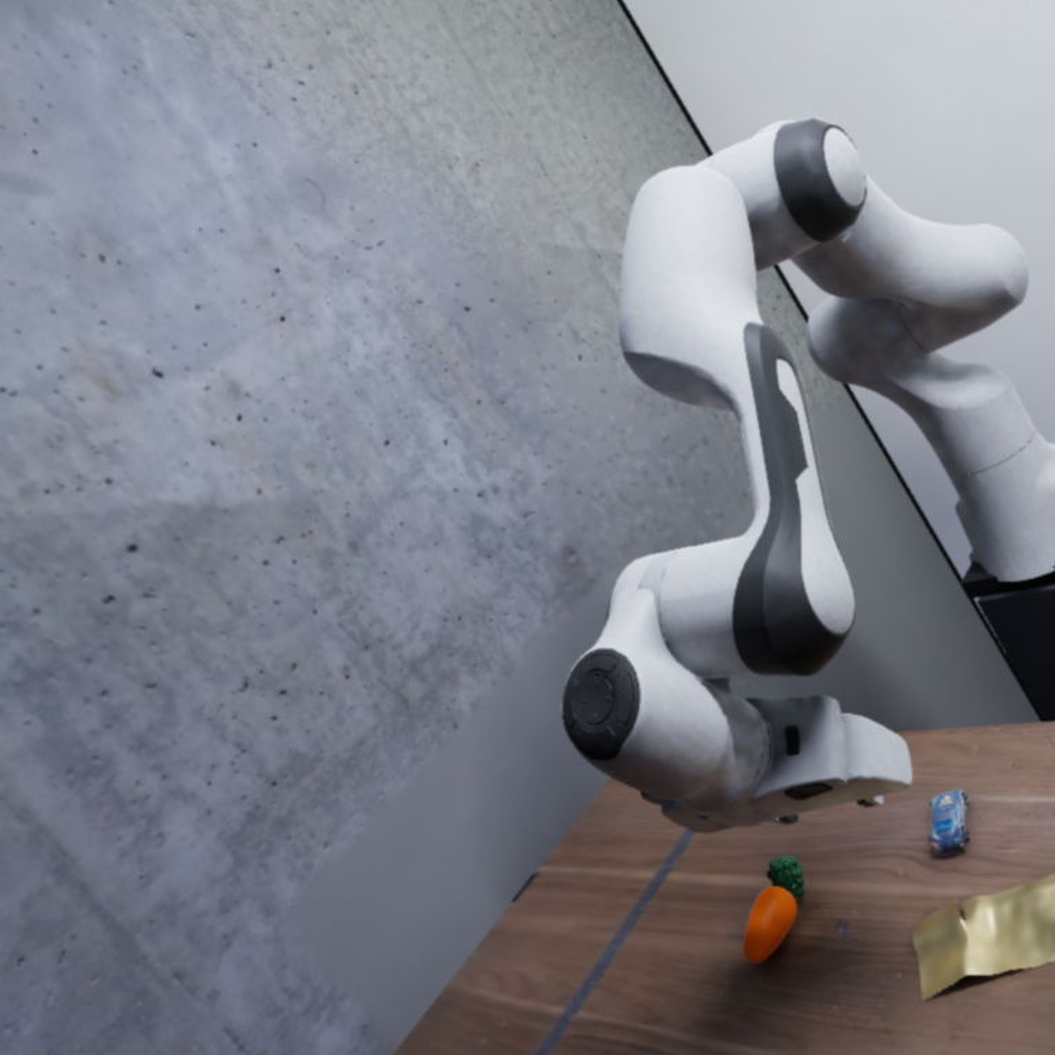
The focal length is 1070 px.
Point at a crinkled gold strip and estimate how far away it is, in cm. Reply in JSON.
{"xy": [1011, 922], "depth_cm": 83.2}
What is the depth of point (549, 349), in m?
1.525
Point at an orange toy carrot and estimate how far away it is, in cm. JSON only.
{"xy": [763, 926], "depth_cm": 94.5}
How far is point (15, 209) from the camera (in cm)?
108.4
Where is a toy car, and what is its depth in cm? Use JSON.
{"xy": [940, 838], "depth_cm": 93.7}
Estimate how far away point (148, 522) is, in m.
1.104
